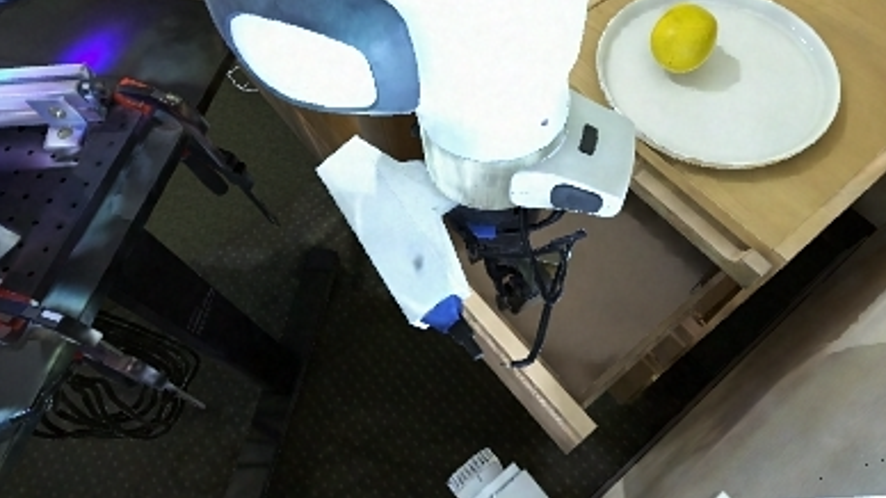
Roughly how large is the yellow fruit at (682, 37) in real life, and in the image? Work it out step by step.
True size ≈ 6.8 cm
Endpoints: (655, 24), (712, 52)
Apparent size = sqrt((712 - 655)^2 + (52 - 24)^2) = 64 px
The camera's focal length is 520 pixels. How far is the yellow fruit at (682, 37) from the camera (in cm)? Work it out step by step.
Distance = focal length * true size / apparent size = 520 * 6.8 / 64 = 55.2 cm
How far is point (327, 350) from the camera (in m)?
1.218
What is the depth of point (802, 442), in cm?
37.9
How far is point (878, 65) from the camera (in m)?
0.601
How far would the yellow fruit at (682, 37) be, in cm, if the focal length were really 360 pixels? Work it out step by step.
Distance = focal length * true size / apparent size = 360 * 6.8 / 64 = 38.2 cm
